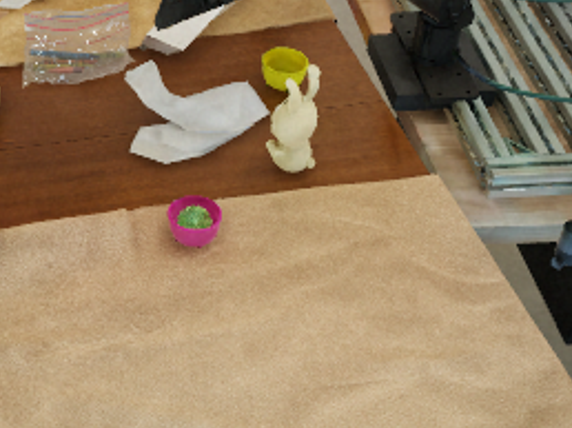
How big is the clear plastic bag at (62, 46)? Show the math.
True size ≈ 13.0 cm
Endpoints: (24, 50), (128, 40)
Size in the image = sqrt((128 - 24)^2 + (50 - 40)^2) = 104 px
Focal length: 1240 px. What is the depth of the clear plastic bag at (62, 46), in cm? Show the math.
Distance = focal length * true size / size in the image = 1240 * 13.0 / 104 = 155.0 cm
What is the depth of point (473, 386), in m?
1.249
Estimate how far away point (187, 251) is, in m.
1.343
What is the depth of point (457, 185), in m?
1.548
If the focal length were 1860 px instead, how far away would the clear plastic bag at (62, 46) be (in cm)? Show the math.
Distance = focal length * true size / size in the image = 1860 * 13.0 / 104 = 232.5 cm
